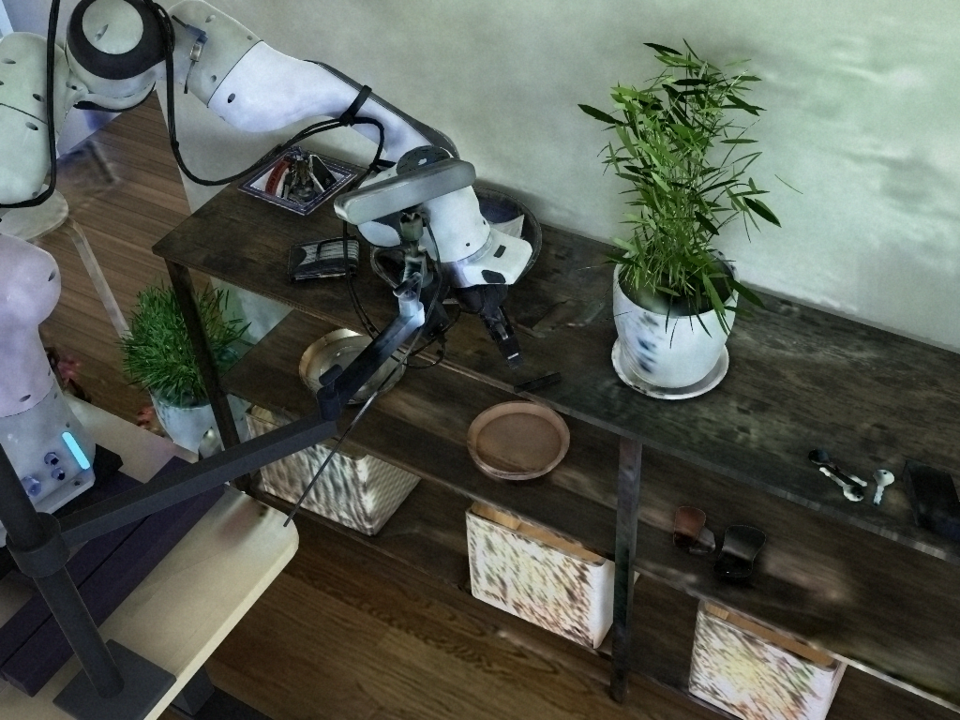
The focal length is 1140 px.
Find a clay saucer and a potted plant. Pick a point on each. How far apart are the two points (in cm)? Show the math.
Clay saucer: pixel (506, 449), depth ≈ 199.9 cm
Potted plant: pixel (682, 300), depth ≈ 152.8 cm
Offset in the image plane ≈ 32.6 cm
Depth offset = 199.9 − 152.8 = 47.1 cm
Distance = √(offset in the image plane² + depth offset²) = √(32.6² + 47.1²) = 57.3 cm
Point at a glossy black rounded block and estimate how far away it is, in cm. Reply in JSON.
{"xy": [729, 562], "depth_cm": 178.2}
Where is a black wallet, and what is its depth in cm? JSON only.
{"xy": [305, 271], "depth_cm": 183.2}
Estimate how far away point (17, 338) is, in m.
1.353
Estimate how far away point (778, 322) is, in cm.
171.6
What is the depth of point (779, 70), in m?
1.531
